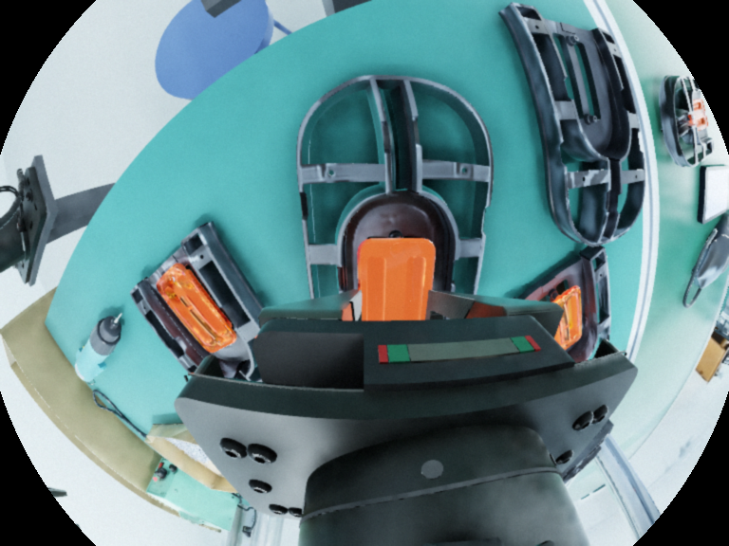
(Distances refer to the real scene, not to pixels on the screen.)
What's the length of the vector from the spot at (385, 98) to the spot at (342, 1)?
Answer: ~0.163 m
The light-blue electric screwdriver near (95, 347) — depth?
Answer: ~0.162 m
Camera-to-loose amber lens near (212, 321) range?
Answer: ~0.166 m
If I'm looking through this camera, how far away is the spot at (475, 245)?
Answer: ~0.130 m
